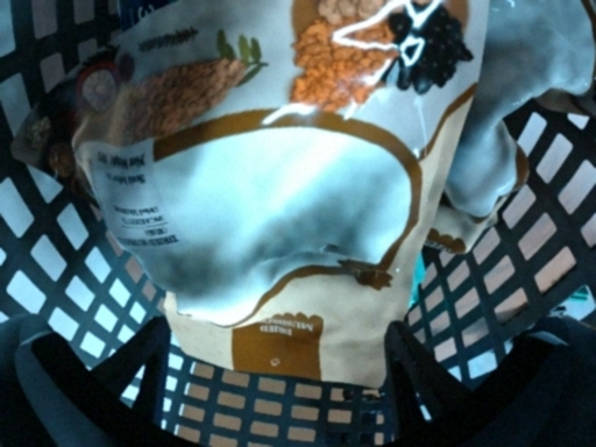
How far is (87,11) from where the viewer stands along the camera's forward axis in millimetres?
116

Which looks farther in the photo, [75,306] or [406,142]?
[75,306]

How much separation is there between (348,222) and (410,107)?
0.045m

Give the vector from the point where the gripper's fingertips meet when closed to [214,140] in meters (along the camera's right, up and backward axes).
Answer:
(-0.008, 0.064, 0.053)

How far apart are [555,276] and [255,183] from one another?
0.481m

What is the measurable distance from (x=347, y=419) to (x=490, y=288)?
68.2 centimetres

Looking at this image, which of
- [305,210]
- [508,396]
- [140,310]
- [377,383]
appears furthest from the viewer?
[140,310]

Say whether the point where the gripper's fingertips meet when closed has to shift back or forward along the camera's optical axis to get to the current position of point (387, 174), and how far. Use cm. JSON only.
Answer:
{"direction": "back", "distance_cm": 3.4}

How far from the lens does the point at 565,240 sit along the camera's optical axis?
0.082 m

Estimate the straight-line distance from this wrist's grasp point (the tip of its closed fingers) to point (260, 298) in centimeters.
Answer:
3.3

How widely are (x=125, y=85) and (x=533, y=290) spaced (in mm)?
188

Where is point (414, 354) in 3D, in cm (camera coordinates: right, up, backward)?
(4.0, -4.5, -7.8)

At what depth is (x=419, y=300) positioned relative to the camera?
0.214 m

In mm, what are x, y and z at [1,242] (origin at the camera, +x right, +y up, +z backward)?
(-125, -8, -62)

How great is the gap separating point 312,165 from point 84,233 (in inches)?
15.78

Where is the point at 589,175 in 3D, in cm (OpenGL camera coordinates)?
(30.4, 5.0, -15.3)

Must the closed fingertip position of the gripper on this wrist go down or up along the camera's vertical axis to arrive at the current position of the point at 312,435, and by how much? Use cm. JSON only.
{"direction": "down", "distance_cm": 63.0}

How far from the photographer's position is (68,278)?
0.106m

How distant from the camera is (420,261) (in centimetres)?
17.6

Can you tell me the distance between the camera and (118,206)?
0.063 m

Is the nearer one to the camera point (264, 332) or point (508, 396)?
point (508, 396)

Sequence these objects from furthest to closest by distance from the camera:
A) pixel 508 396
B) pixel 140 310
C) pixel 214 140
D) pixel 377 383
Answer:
pixel 140 310
pixel 377 383
pixel 214 140
pixel 508 396

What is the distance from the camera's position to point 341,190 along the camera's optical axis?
75mm

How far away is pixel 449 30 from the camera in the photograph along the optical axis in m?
0.040

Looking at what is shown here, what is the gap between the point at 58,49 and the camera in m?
0.063

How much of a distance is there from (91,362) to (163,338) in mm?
99
